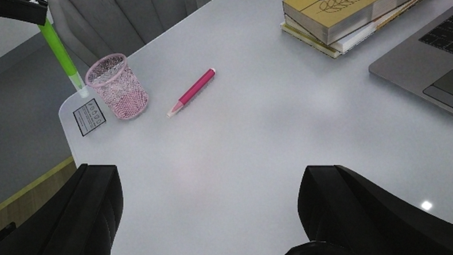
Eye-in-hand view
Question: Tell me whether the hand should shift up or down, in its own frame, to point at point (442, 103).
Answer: down

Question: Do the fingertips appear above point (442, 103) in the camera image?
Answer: no

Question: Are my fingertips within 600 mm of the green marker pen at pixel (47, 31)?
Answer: yes

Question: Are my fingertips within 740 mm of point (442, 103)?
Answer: yes

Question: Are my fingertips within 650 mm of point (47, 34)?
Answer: yes

